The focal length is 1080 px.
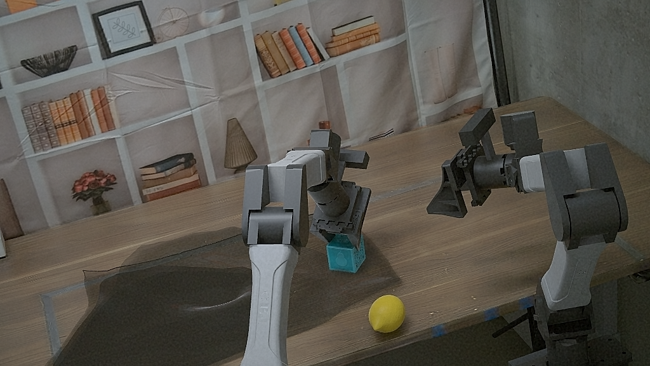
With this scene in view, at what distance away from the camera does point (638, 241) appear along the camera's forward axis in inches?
79.81

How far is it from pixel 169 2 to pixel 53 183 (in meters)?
0.458

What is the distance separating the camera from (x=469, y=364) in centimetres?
315.8

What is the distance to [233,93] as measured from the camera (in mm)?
2380

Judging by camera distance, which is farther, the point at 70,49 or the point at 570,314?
the point at 70,49

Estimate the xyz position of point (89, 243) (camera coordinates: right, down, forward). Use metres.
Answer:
(-0.496, 0.128, 2.285)

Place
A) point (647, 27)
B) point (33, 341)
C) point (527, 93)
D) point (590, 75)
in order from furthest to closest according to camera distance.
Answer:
point (527, 93), point (590, 75), point (647, 27), point (33, 341)

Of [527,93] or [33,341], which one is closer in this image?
[33,341]

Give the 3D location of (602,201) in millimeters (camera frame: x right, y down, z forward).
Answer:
(369, 24, 1440)

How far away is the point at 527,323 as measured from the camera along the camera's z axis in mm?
3156

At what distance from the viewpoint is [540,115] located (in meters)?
2.557

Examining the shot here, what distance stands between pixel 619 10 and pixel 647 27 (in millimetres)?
102

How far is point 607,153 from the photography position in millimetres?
1470

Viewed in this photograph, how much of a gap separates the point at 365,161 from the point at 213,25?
525 millimetres

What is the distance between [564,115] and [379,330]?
93.1 centimetres

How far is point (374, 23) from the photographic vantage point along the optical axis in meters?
2.449

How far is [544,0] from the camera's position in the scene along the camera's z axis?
255.8 centimetres
